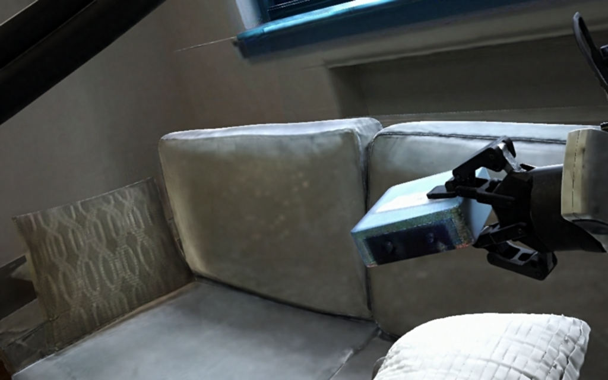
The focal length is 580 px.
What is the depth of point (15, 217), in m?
1.756
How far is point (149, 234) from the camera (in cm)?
182.3
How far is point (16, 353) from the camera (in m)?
1.728
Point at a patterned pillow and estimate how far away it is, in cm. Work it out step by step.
Position in the image: (86, 286)
Opposite edges: (33, 285), (177, 243)
Span in pixels = sqrt((177 - 33)**2 + (285 - 243)**2) = 150 px
Actual span ~ 43.8 cm
Distance from the camera = focal length * actual span / span in pixels = 580 * 43.8 / 150 = 169.4 cm
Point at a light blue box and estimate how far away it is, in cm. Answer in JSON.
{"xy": [377, 234], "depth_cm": 58.7}
